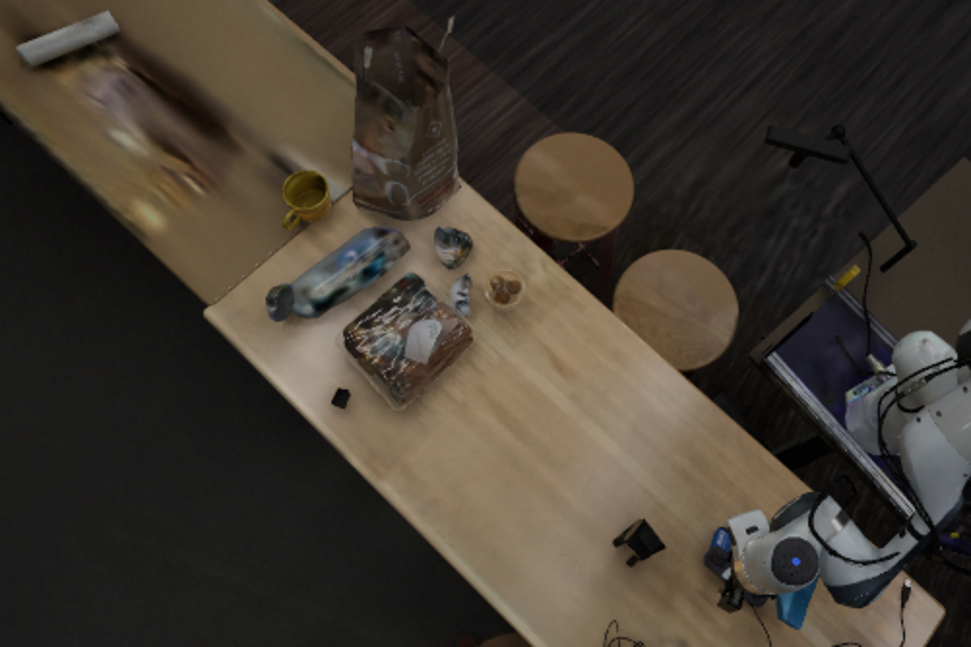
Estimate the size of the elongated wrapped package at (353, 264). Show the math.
True span: about 30.6 cm
Endpoints: (271, 318), (402, 234)
Span in pixels = sqrt((402 - 271)^2 + (318 - 234)^2) = 156 px
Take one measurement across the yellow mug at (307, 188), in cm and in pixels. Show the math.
True span: about 10.7 cm
Endpoints: (307, 170), (307, 220)
Span in pixels = 220 - 170 = 50 px
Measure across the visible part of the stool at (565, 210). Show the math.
True span: about 29.7 cm
Endpoints: (513, 197), (619, 224)
Span in pixels = sqrt((619 - 513)^2 + (224 - 197)^2) = 109 px
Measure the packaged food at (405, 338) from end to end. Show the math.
True span: about 28.4 cm
Endpoints: (364, 377), (470, 279)
Span in pixels = sqrt((470 - 364)^2 + (377 - 279)^2) = 144 px
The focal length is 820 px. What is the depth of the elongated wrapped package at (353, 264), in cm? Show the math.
Depth = focal length * true span / span in pixels = 820 * 30.6 / 156 = 160.8 cm
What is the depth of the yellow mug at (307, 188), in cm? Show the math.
Depth = focal length * true span / span in pixels = 820 * 10.7 / 50 = 175.5 cm
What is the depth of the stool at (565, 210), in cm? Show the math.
Depth = focal length * true span / span in pixels = 820 * 29.7 / 109 = 223.4 cm
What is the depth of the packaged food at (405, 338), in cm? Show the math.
Depth = focal length * true span / span in pixels = 820 * 28.4 / 144 = 161.7 cm
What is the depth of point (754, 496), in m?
1.681
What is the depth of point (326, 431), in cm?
162.6
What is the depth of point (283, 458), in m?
2.524
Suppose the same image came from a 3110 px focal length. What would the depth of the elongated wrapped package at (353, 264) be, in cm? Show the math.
Depth = focal length * true span / span in pixels = 3110 * 30.6 / 156 = 610.0 cm
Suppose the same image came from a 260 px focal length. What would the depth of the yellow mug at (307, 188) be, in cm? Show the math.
Depth = focal length * true span / span in pixels = 260 * 10.7 / 50 = 55.6 cm
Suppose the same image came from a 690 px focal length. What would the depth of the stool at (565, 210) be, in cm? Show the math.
Depth = focal length * true span / span in pixels = 690 * 29.7 / 109 = 188.0 cm
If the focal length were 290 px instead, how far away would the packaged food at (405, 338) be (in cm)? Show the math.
Depth = focal length * true span / span in pixels = 290 * 28.4 / 144 = 57.2 cm
